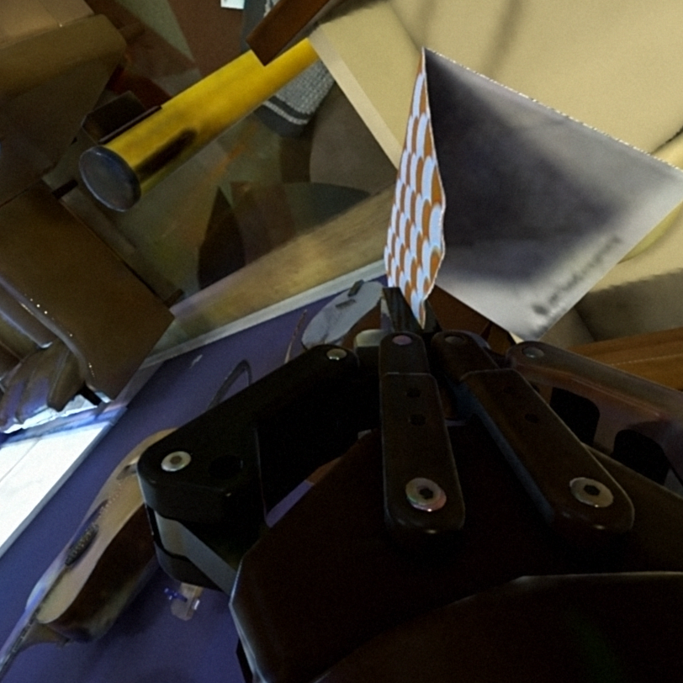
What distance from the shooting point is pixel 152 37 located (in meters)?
1.460

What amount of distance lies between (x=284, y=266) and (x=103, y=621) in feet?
4.429

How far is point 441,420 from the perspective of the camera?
93mm

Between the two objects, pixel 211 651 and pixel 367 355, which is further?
pixel 211 651

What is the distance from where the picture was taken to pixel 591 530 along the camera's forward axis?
0.072m

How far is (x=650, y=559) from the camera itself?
0.074 metres

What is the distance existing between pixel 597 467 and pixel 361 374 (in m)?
0.057

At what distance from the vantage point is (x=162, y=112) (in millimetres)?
495

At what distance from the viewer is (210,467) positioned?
0.088 metres

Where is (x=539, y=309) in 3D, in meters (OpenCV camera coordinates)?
(0.066, -0.011, 0.166)

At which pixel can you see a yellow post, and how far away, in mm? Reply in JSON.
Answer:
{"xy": [123, 166], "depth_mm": 441}

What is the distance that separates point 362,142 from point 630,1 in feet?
4.149

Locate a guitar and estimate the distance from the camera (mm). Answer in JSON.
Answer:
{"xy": [116, 558], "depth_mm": 1042}

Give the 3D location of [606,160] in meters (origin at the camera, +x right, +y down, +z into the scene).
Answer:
(0.059, -0.041, 0.110)

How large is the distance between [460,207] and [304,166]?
1538mm

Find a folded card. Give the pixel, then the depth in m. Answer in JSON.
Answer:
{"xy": [529, 210], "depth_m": 0.136}

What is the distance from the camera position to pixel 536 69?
0.291 metres

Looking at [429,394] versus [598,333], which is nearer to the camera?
[429,394]

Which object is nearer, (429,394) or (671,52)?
(429,394)

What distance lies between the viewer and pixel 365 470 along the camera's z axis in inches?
3.55
